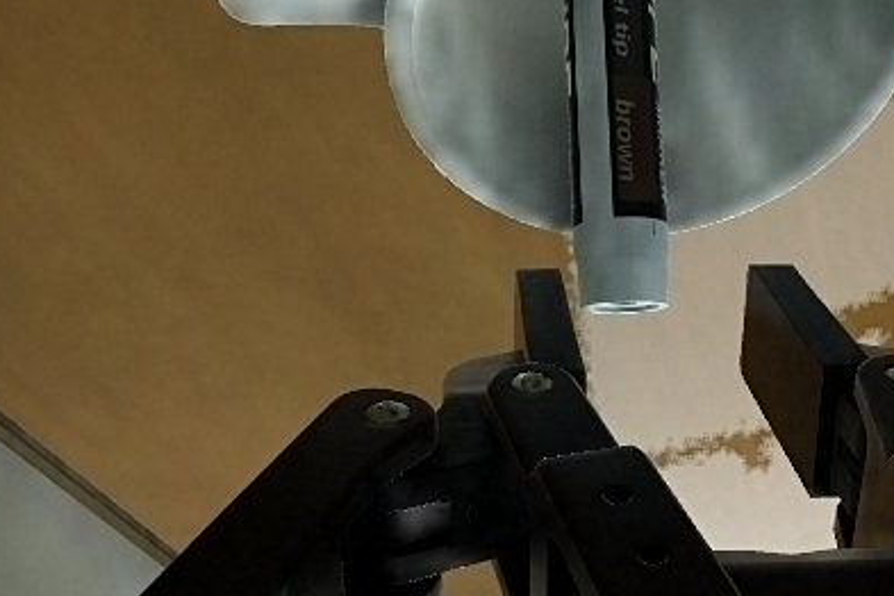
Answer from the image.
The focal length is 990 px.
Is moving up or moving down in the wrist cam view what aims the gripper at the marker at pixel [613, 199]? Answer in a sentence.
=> Going by the hand-eye camera, the hand must shift toward the marker at pixel [613, 199] up.
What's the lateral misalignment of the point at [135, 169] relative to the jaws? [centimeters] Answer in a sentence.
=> The left-right offset of the point at [135, 169] with respect to the end effector is 13cm left.
